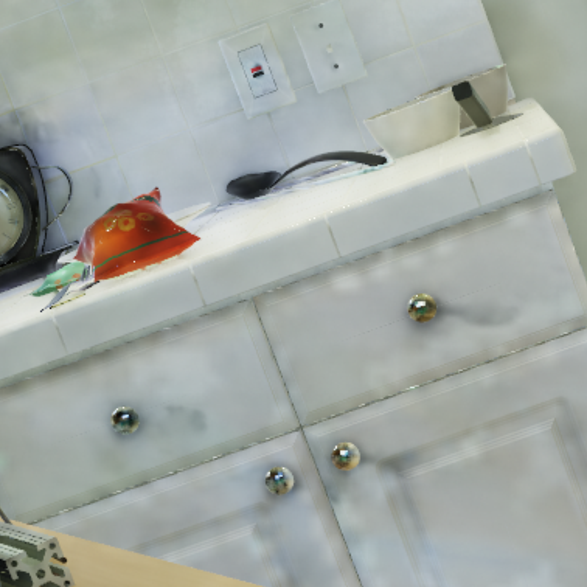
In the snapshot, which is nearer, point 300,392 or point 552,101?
point 300,392

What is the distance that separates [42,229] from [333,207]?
2.295 ft

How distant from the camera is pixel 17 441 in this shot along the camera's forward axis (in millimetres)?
1959

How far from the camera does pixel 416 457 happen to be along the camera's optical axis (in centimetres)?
192.8

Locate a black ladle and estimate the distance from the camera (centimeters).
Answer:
(252, 190), 248.1 centimeters

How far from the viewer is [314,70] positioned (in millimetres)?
2475

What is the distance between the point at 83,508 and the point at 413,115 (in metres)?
0.636

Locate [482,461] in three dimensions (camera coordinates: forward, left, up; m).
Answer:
(1.918, -0.203, -0.182)

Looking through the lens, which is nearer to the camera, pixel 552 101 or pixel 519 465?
pixel 519 465

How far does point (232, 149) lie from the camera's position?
8.231 ft

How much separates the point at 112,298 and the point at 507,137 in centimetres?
46.9

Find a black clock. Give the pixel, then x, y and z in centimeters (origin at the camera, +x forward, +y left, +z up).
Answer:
[5,202], at (247.9, 39.5, 12.5)

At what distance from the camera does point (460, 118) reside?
2329mm

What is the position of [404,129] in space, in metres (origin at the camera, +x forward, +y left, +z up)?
(2.215, -0.138, 0.204)

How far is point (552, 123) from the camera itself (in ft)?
6.317

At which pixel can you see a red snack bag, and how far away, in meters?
(143,227), 1.997 meters

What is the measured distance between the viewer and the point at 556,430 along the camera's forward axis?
190.8 centimetres

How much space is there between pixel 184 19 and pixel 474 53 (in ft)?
1.334

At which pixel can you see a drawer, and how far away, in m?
(152,395), 1.938 m

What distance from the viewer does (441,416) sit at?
6.280 feet

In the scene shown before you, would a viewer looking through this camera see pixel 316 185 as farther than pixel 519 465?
Yes
